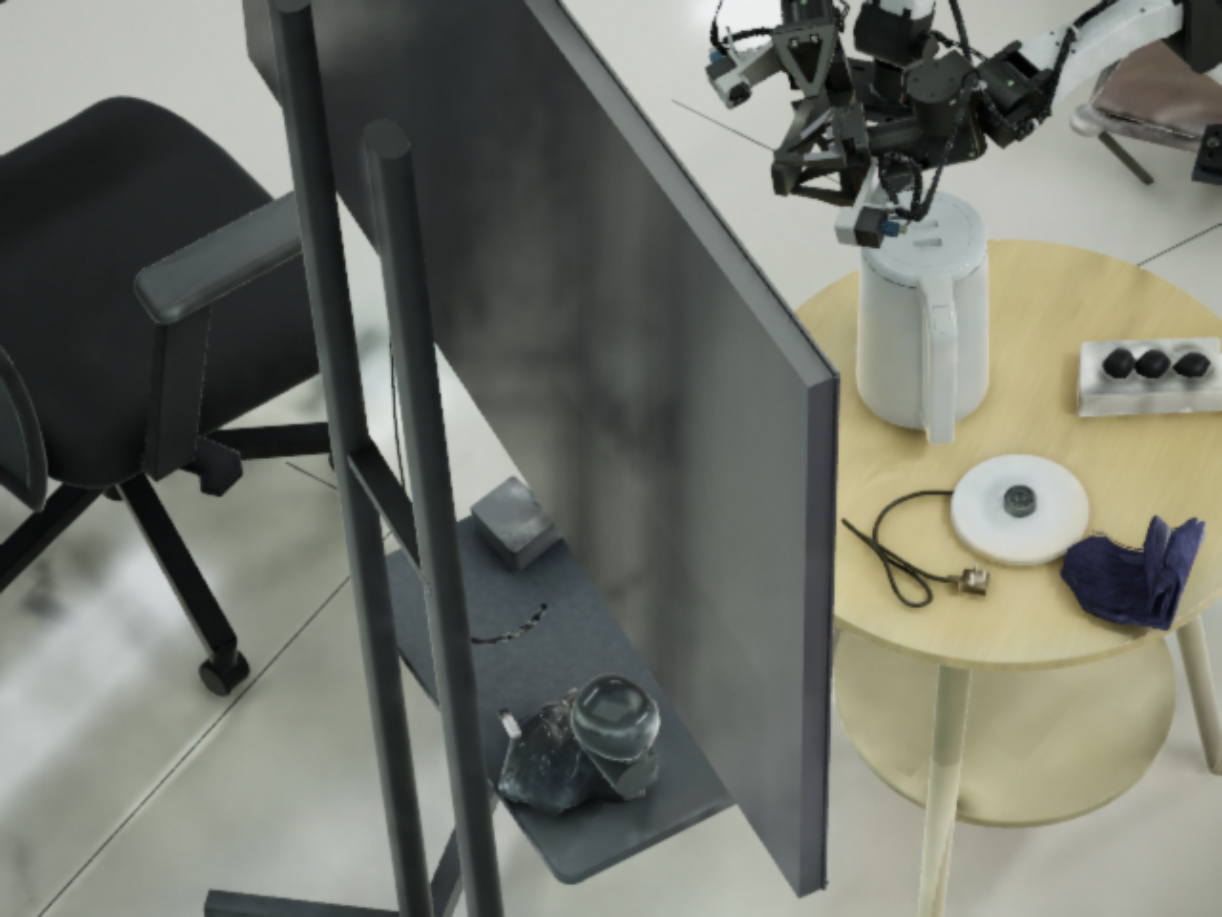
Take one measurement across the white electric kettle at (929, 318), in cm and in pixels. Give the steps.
Actual size ≈ 14.0 cm
Edges: (857, 318), (988, 318)
Size in the image = 988 − 857 = 131 px
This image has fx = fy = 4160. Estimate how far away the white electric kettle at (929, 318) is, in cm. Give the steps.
Distance = focal length × actual size / size in the image = 4160 × 14.0 / 131 = 444.6 cm
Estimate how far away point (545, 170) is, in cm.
371.7
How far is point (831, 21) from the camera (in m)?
4.367
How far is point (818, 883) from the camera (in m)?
3.822
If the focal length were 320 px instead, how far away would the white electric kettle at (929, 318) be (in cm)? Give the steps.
Distance = focal length × actual size / size in the image = 320 × 14.0 / 131 = 34.2 cm
